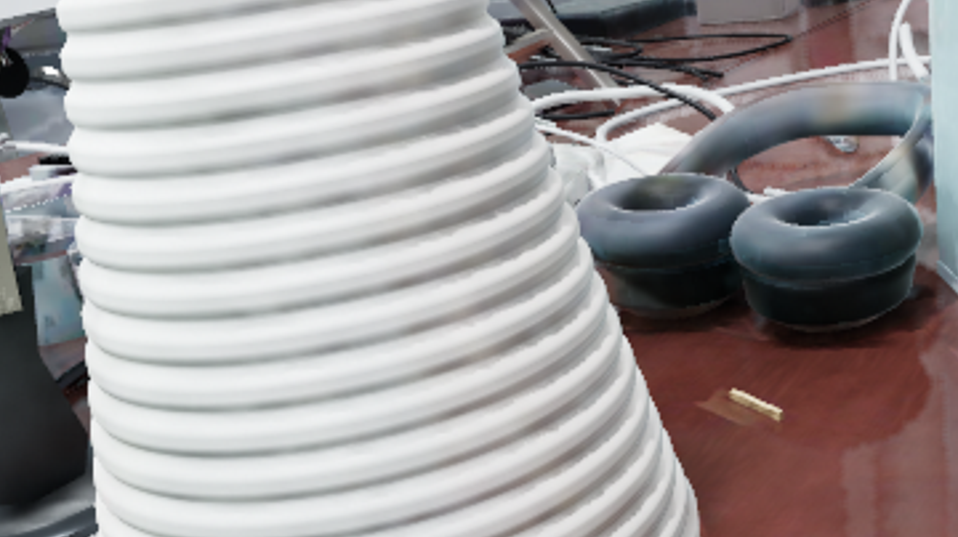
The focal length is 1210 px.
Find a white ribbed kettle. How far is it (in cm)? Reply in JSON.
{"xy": [373, 530], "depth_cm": 27.0}
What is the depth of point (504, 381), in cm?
27.8
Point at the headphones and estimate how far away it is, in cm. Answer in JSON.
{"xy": [661, 235], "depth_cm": 50.3}
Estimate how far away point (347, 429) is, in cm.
26.5
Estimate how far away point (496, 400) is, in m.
0.279
